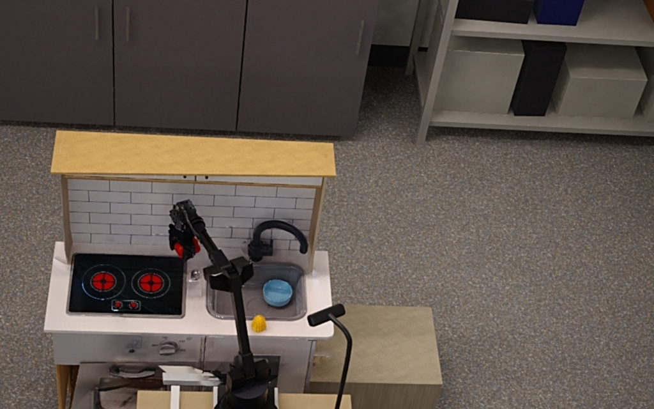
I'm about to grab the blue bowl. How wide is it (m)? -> Around 0.08 m across.
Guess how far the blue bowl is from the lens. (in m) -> I'd estimate 3.23 m.
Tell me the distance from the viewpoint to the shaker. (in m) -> I'd estimate 3.07 m.
